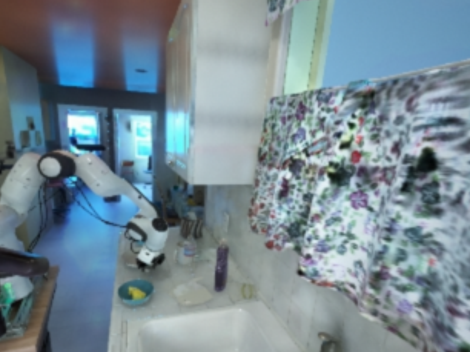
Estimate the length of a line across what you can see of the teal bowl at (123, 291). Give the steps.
Actual size ~ 14.7 cm
Edges: (118, 292), (153, 292)
Apparent size = 153 - 118 = 35 px
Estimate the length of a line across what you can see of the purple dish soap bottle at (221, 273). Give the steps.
Actual size ~ 21.8 cm
Edges: (220, 291), (223, 244)
Apparent size = sqrt((223 - 220)**2 + (291 - 244)**2) = 47 px
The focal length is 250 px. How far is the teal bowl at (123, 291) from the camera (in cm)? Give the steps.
Distance from the camera = focal length * actual size / apparent size = 250 * 14.7 / 35 = 105.0 cm
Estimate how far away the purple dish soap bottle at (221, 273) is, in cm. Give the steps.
Distance from the camera = focal length * actual size / apparent size = 250 * 21.8 / 47 = 116.0 cm
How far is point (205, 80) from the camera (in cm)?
95.8
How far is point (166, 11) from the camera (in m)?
1.816
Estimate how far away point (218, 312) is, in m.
1.009
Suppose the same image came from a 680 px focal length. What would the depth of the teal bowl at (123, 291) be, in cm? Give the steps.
Distance from the camera = focal length * actual size / apparent size = 680 * 14.7 / 35 = 285.6 cm
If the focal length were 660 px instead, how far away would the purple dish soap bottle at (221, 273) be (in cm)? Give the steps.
Distance from the camera = focal length * actual size / apparent size = 660 * 21.8 / 47 = 306.1 cm
